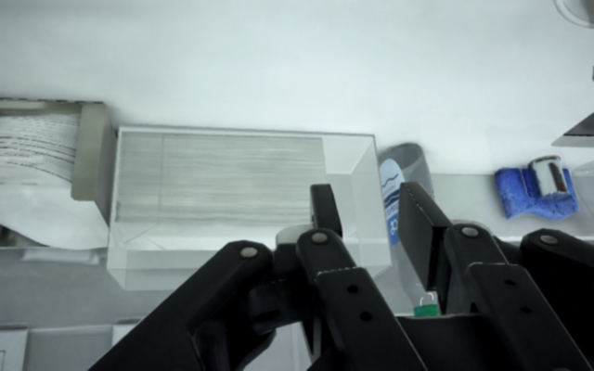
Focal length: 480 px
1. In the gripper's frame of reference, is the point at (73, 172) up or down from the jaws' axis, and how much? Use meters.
Down 0.087 m
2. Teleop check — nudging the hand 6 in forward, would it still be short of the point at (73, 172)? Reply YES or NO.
YES
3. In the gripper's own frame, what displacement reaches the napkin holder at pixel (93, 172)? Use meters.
Left 0.205 m, down 0.089 m and forward 0.288 m
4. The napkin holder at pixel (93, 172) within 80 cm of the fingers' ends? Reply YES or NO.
YES
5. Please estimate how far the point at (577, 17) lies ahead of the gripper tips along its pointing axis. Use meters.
Approximately 0.060 m
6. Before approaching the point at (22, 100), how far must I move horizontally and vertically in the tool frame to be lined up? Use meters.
Left 0.280 m and down 0.027 m
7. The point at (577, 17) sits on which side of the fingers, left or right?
Right
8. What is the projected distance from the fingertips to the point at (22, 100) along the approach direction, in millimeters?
Approximately 334 mm
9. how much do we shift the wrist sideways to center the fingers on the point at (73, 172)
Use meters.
Left 0.223 m
